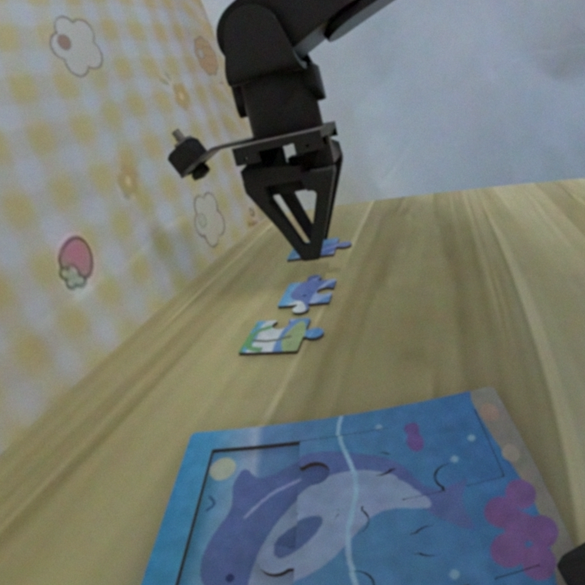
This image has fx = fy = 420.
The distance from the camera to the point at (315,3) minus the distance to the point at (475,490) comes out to 10.9 centimetres.
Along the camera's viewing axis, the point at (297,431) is 18.5 centimetres out.
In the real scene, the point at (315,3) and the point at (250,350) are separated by 23.9 centimetres, point to point.
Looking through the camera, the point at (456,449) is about 15.3 centimetres away.
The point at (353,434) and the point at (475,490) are 6.0 centimetres apart.
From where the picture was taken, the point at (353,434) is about 17.6 centimetres away.
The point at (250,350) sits 26.5 centimetres from the camera.
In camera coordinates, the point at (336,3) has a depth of 23.9 centimetres.
